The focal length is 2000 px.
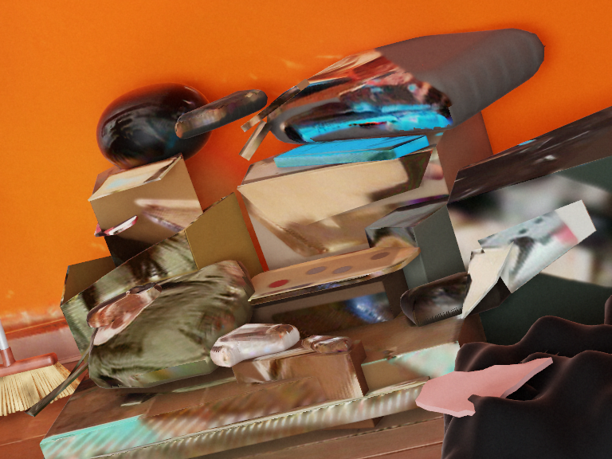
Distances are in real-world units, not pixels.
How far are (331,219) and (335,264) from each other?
0.13 metres

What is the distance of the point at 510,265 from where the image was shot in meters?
3.71

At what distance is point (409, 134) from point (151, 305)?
0.63 m

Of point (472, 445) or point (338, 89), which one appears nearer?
point (472, 445)

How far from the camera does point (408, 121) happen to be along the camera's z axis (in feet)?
13.07

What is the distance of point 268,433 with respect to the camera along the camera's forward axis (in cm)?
378.0

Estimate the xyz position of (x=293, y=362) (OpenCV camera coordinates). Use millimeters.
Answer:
(-23, 250, 3754)

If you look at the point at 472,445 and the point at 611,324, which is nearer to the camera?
the point at 472,445

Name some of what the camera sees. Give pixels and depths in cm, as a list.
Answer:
- olive rucksack (191, 306): 388.7 cm
- black helmet (134, 130): 409.3 cm
- flat bright blue slab (356, 154): 396.7 cm

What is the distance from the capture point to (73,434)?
3876mm

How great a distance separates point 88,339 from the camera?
407.8 cm

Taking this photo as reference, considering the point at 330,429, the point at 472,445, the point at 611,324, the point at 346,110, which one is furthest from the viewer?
the point at 346,110

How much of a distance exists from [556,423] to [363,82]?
41.57 inches

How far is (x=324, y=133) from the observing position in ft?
13.40

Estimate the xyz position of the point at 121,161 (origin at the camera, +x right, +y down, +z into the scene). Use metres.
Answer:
(-0.383, -0.141, 4.139)

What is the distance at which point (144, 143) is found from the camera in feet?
13.42

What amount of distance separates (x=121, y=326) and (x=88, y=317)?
87 millimetres

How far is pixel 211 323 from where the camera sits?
3.86 metres
